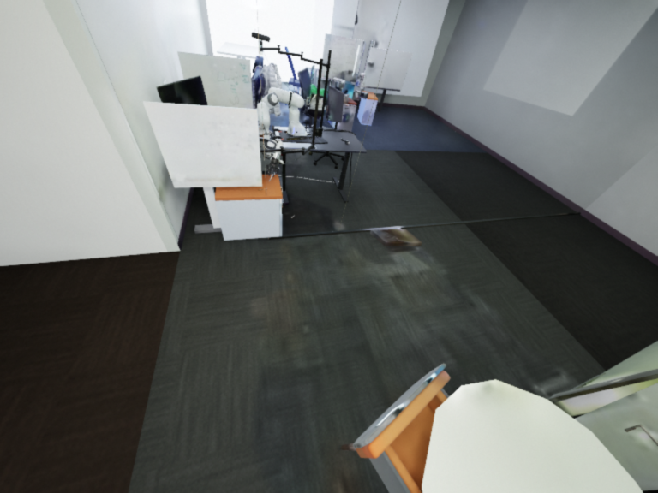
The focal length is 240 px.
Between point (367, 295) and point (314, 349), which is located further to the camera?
point (367, 295)

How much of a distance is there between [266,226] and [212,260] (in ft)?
1.985

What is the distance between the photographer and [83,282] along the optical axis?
75.91 inches

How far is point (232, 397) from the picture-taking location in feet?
5.057

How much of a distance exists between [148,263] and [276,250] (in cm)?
113.5

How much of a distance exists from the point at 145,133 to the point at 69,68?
1.704ft

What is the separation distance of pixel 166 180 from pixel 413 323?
253.0 cm

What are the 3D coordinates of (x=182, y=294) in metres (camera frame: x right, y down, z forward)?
(-1.226, 0.404, 1.981)

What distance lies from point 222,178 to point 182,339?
1.311m

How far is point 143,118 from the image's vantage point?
1743 mm

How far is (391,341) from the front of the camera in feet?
6.441

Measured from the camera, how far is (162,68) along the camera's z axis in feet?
7.318

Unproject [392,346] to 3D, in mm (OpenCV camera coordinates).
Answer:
(522, 816, 1940)

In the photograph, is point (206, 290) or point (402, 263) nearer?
point (206, 290)

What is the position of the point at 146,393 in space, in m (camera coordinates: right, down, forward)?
(-1.144, 0.923, 1.492)

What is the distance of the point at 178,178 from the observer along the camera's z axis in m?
1.942

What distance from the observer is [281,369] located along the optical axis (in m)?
1.699

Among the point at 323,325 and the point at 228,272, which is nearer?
the point at 323,325

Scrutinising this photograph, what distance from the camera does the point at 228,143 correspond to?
72.75 inches

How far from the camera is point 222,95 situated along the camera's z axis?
9.054ft

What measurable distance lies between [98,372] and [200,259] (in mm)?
1033
